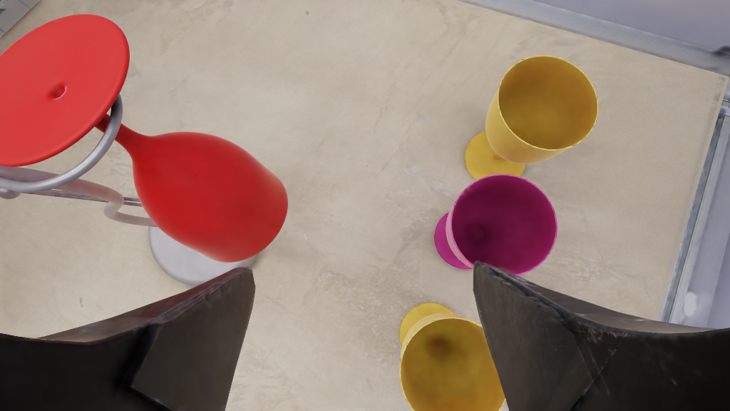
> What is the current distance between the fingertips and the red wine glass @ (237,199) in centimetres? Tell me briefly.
My estimate: 12.8 cm.
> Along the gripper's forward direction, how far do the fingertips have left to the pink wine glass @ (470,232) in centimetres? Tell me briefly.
Approximately 17.7 cm.
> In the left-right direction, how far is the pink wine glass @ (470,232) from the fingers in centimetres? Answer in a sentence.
It comes to 11.8 cm right.
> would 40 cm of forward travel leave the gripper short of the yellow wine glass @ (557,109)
No
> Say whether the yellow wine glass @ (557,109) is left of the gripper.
No
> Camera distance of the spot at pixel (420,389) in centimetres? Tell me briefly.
Looks like 33.8 cm.
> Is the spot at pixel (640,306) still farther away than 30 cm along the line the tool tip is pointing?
No
